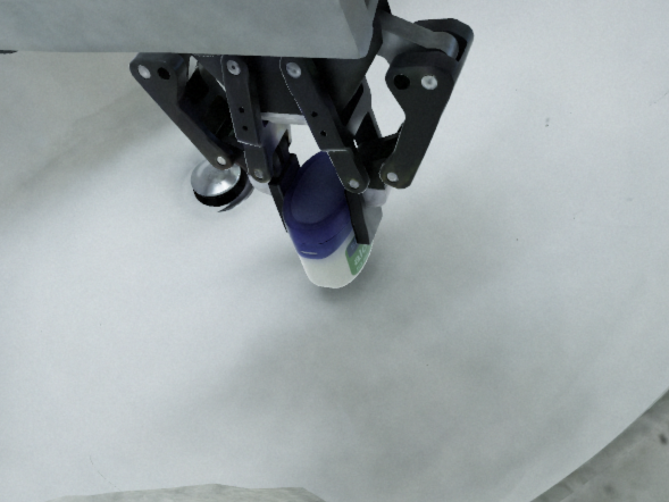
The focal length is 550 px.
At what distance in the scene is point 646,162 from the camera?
0.897 ft

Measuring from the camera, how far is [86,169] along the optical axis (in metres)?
0.39

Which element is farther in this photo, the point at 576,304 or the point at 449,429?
the point at 576,304

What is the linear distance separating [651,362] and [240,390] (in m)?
0.19

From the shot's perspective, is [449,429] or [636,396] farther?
[449,429]

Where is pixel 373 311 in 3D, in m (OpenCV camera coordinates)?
(0.020, 0.036, 0.295)

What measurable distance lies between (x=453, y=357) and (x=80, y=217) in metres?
0.26

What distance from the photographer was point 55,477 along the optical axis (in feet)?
0.78

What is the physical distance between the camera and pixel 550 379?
0.23m

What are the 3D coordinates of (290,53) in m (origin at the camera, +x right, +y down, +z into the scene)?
(-0.008, -0.032, 0.103)

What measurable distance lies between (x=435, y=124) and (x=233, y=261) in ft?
0.57

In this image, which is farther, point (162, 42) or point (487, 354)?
point (487, 354)

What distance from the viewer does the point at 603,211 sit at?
0.28 meters

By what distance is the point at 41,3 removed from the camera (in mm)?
110

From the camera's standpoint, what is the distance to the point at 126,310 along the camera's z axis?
326 mm

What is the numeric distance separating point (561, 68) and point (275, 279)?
19.6 cm

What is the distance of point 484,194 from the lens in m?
0.33
